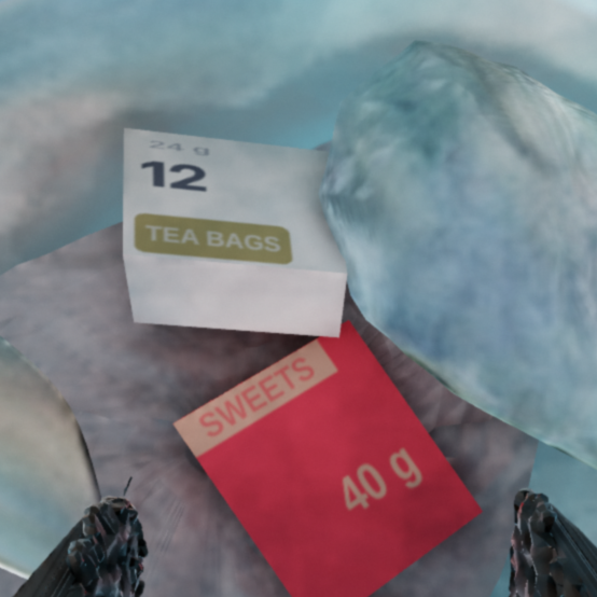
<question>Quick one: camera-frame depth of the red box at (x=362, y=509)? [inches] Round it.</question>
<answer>8</answer>
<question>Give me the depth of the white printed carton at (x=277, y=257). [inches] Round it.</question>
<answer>7</answer>
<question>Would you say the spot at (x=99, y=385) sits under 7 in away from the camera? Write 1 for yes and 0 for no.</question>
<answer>0</answer>
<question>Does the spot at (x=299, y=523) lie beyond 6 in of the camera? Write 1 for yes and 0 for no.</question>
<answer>1</answer>
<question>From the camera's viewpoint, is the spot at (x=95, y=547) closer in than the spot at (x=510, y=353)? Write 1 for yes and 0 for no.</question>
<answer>1</answer>
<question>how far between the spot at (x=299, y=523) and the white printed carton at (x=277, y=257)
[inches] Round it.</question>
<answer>3</answer>
